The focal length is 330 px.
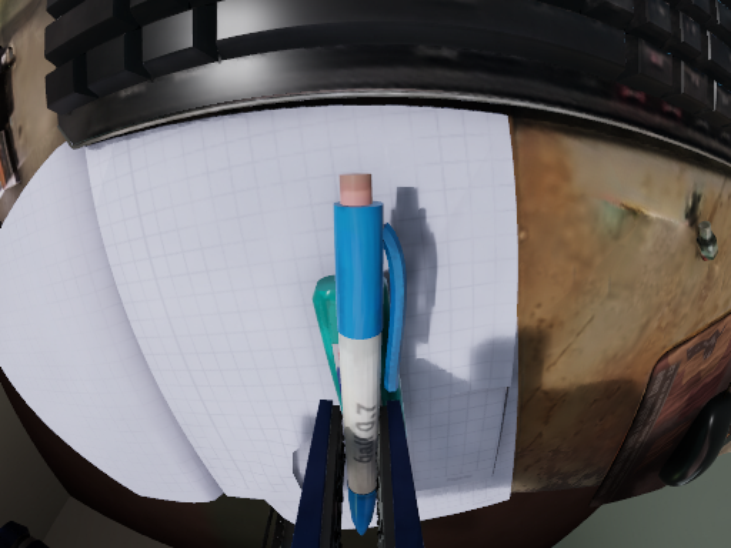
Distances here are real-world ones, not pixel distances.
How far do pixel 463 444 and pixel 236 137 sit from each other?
6.15 inches

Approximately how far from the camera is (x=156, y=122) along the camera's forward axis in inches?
3.15

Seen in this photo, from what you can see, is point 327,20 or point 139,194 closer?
point 327,20

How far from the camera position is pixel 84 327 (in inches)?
4.11

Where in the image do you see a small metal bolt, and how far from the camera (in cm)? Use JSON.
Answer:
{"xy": [708, 246], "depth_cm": 9.3}

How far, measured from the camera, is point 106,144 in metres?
0.09

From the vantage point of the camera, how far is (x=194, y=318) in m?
0.11

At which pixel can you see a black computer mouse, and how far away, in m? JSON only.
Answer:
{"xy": [697, 434], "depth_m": 0.146}

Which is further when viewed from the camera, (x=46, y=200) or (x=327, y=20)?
(x=46, y=200)

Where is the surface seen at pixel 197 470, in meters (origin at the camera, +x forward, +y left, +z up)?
(0.139, 0.092, -0.107)

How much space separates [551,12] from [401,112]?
0.05 meters

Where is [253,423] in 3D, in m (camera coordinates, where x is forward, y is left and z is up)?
(0.127, 0.049, -0.066)

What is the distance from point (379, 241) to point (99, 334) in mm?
130

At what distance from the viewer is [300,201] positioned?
0.10m

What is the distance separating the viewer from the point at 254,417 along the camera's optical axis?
12.6cm

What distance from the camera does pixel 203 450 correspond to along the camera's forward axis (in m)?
0.14

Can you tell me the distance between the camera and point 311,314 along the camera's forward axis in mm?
110

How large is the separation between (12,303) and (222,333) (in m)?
0.13
